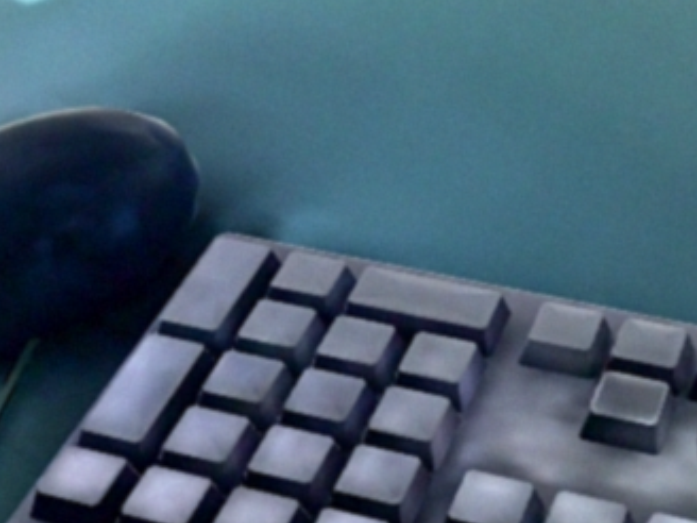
### whether the black mouse near (3,271) is farther from the viewer than point (653,496)
Write 1 for yes and 0 for no.
1

### Find the depth of point (377,468). Use cm. Round it.
33

### Estimate the distance between the camera and point (219,373). Use cm. Round it.
35

### what depth is point (164,434) at
Use cm. Round it.
35

### Based on this photo, what's the distance between the black mouse near (3,271) and point (164,434)? Use cm. Round it.
7

### What's the depth to point (583,405)? Use cm. Round it.
35

### i need the depth for point (419,515)
Use cm. Round it.
33

### Report the depth value at point (428,490). Use cm. Round it.
33

